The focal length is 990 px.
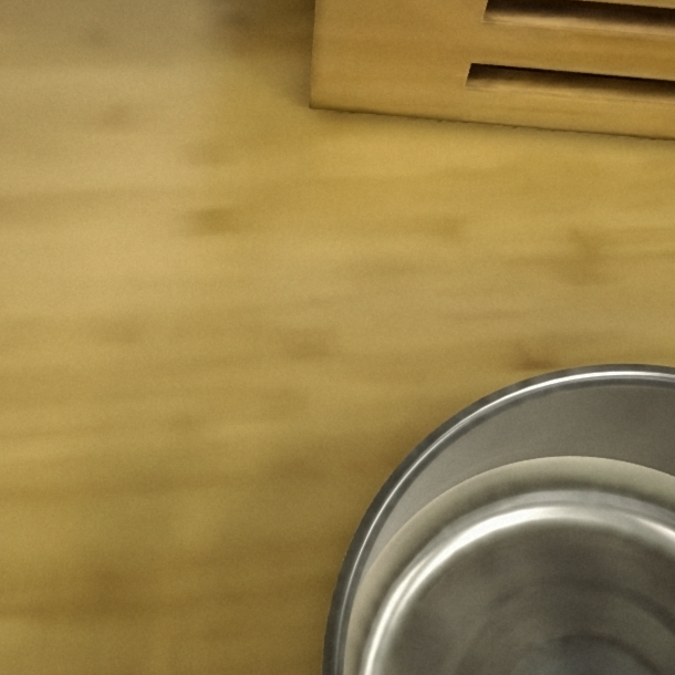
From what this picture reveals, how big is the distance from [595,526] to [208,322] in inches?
4.19

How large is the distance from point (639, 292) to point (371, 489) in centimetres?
9.2

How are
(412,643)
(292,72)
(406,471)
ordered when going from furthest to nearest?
1. (292,72)
2. (412,643)
3. (406,471)

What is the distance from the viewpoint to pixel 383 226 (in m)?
0.269

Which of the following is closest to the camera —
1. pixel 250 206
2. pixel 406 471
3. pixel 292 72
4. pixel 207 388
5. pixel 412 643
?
pixel 406 471

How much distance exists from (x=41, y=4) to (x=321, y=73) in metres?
0.095

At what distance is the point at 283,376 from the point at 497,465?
5.8 cm

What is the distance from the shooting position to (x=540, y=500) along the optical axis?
23.4 cm

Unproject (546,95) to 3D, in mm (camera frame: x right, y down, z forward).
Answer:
(58, -68, 275)

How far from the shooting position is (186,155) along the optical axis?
276 mm

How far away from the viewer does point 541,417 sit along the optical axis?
0.659ft

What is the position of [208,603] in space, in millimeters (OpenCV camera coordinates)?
(-29, 59, 220)

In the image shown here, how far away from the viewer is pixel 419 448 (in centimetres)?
18.1

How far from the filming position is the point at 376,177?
27.7 cm

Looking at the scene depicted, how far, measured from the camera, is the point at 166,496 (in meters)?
0.230

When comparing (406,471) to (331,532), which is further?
(331,532)

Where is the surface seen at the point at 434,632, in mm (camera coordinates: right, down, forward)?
(21, 65, 220)

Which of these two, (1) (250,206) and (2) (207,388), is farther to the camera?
(1) (250,206)

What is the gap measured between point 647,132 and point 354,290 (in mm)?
101

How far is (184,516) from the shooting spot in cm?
22.9

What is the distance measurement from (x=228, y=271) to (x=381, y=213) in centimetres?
4.6

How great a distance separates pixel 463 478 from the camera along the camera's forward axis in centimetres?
21.9

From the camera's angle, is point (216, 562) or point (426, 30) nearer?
point (216, 562)
